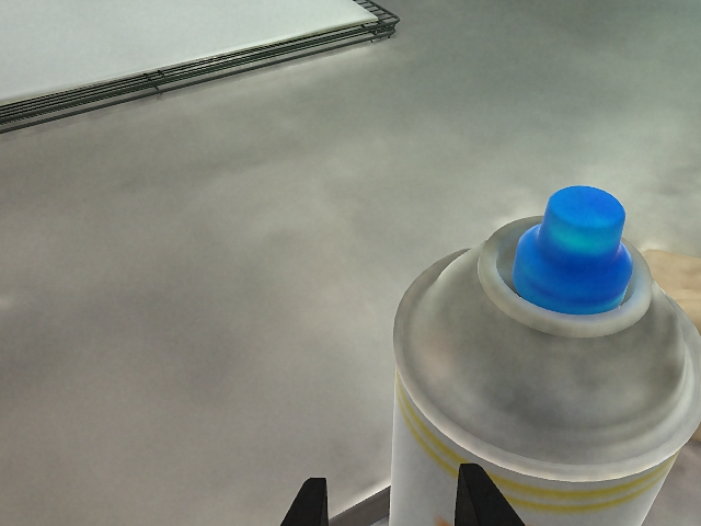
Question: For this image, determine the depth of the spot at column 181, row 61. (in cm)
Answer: about 74.0 cm

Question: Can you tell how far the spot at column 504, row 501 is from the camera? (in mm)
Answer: about 94 mm

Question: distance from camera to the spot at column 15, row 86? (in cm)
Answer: about 70.1 cm

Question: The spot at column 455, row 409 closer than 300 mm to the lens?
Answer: yes

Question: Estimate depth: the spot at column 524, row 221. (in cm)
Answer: about 14.4 cm

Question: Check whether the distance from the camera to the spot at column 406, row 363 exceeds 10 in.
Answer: no

